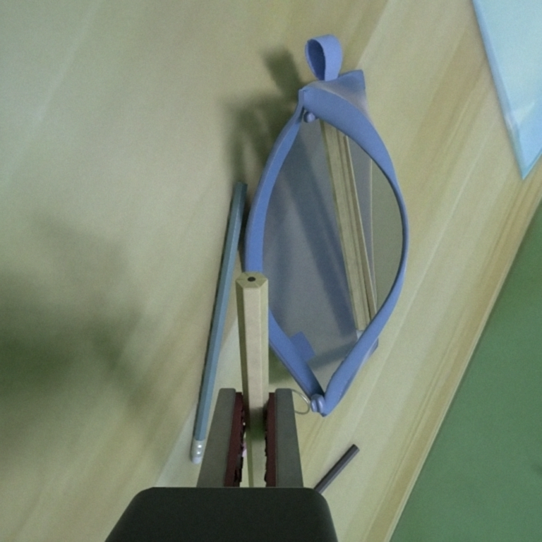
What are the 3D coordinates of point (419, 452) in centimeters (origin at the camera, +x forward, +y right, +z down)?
(43.4, 17.1, 21.0)

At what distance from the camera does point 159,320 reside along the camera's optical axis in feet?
0.733

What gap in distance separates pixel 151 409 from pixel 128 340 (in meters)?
0.050

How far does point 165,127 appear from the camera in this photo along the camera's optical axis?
20.1cm

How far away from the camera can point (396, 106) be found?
0.291 metres

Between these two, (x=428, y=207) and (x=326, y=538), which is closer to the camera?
(x=326, y=538)

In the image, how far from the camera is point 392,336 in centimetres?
35.5

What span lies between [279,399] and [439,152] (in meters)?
0.298

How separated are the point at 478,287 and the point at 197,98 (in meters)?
0.367

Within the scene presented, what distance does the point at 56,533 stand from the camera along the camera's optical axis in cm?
21.8

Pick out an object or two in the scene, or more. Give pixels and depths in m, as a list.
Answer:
- dark grey pencil (327, 480): 0.340 m
- blue-grey pencil (235, 216): 0.229 m
- wooden pencil (334, 163): 0.215 m

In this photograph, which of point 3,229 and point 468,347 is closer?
point 3,229

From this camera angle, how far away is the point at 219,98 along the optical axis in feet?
0.700

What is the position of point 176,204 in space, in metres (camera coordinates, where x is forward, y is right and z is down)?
(0.213, -0.054, -0.038)

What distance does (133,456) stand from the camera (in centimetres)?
23.4

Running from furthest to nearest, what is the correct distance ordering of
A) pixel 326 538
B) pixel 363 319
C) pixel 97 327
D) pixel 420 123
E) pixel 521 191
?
pixel 521 191, pixel 420 123, pixel 363 319, pixel 97 327, pixel 326 538

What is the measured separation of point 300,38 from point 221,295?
6.56 inches

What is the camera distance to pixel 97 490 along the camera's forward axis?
0.226 m
